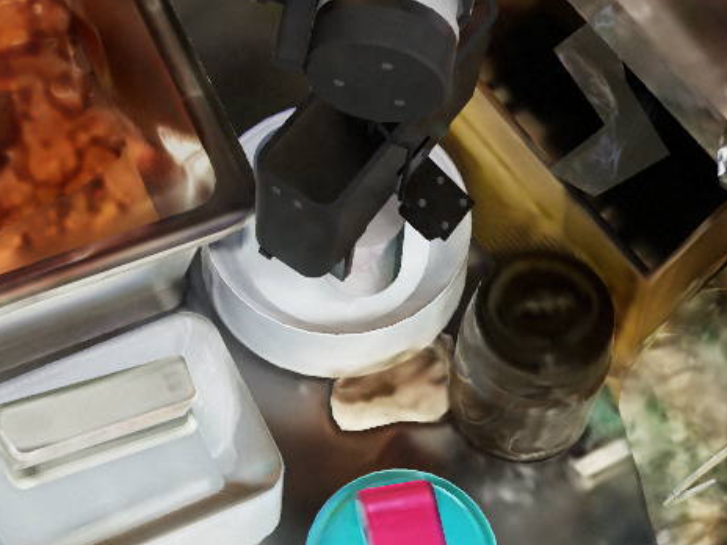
**Nearer to camera: point 69,91, or point 94,505? Answer in a sentence.**
Point 94,505 is nearer.

**Find the distance between point 91,238 and the camera. Round it. Tell me briefly.**
Around 114cm.

**Does the gap between the lens and point 452,492 exceed 200cm? Write 1 for yes and 0 for no.**
0

